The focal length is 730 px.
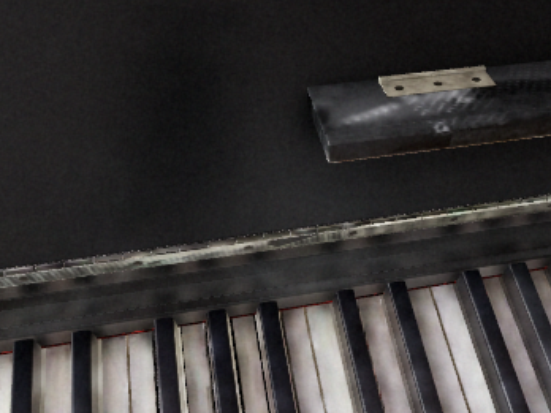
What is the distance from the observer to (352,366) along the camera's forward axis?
1.201ft

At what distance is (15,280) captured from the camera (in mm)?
336

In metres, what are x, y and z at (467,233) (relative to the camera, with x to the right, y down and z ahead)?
(0.101, 0.014, 0.381)

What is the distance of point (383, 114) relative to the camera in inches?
12.04

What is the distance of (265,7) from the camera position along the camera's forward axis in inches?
12.45

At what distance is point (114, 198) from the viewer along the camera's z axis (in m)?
0.327

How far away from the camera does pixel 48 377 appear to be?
377 millimetres

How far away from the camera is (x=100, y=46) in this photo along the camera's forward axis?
312 mm

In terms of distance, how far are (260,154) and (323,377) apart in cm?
12.3

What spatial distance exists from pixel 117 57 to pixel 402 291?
18.7 centimetres

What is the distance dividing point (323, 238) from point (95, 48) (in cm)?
13.4

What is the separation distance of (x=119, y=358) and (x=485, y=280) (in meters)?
0.201

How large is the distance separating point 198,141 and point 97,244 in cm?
6.4

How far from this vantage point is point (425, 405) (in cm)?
35.2

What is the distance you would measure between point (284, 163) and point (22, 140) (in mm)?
113

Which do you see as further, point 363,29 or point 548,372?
point 548,372

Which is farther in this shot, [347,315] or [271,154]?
[347,315]

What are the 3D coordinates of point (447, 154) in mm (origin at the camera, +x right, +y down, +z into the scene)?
(81, -25, 341)

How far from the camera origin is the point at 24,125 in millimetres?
316

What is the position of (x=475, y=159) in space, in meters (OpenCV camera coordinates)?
(0.095, -0.023, 0.343)
